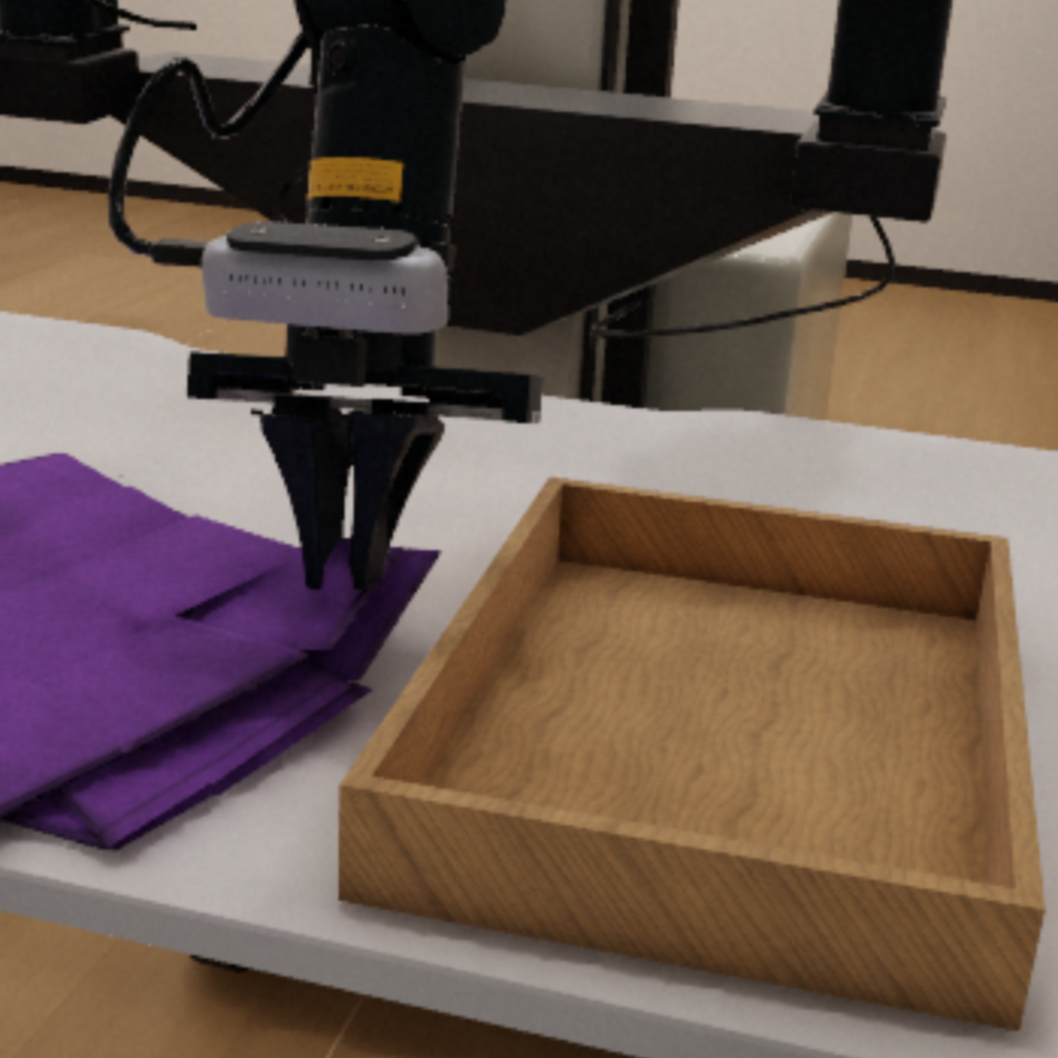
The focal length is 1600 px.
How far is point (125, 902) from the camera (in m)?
0.510
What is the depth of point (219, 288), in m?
0.561
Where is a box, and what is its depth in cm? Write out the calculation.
Position in the image: (887, 835)
Edges: (417, 670), (1033, 788)
Apparent span = sqrt((1033 - 417)**2 + (788 - 670)**2) = 627 px
True span ~ 21.1 cm
Distance from the camera = focal length * true span / apparent span = 1600 * 21.1 / 627 = 53.8 cm
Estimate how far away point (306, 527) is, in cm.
63.8
